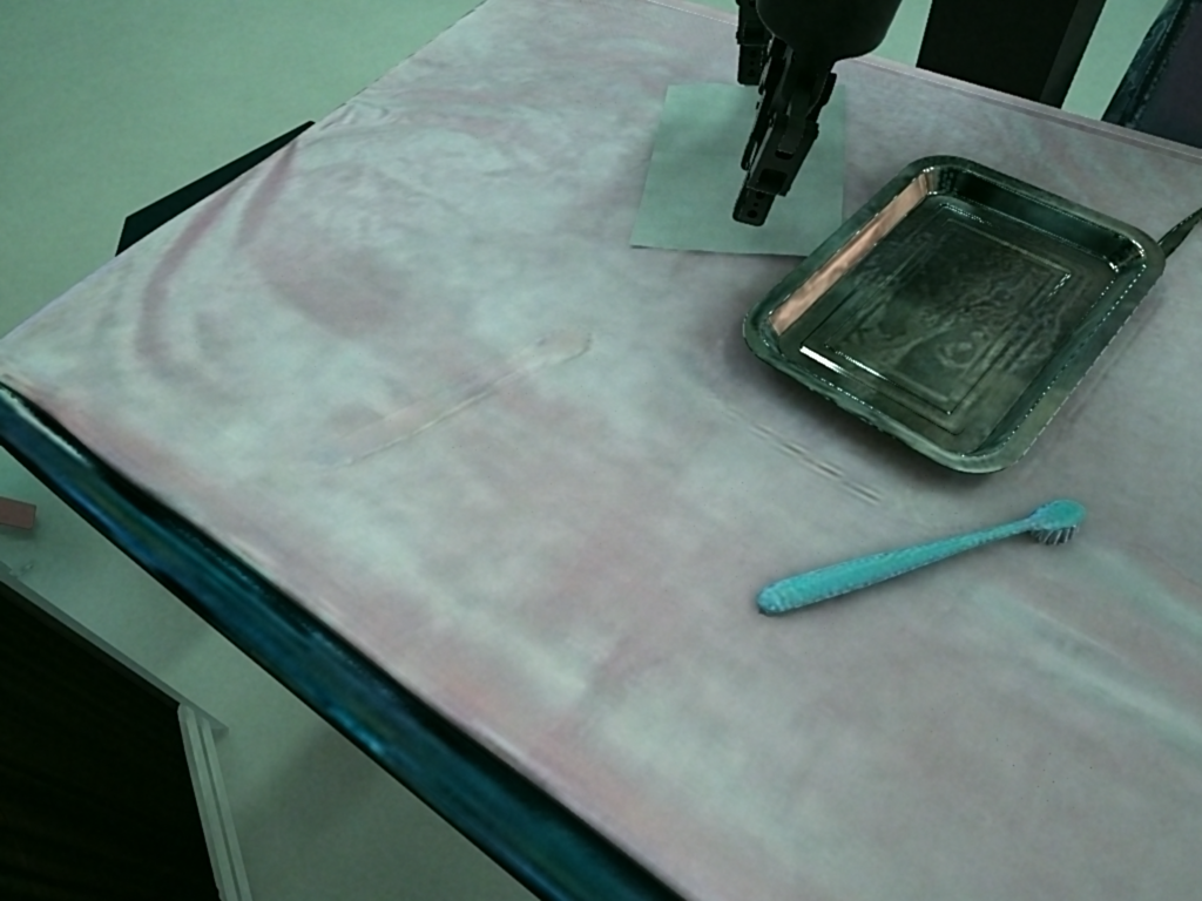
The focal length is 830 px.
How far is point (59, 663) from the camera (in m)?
0.852
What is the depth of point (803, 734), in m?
0.404
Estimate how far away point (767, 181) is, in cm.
49.5
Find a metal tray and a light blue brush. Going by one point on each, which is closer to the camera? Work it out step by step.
Metal tray: at (959, 293), depth ≈ 56.3 cm
Light blue brush: at (769, 598), depth ≈ 43.9 cm
Depths: 43.9 < 56.3
Answer: light blue brush
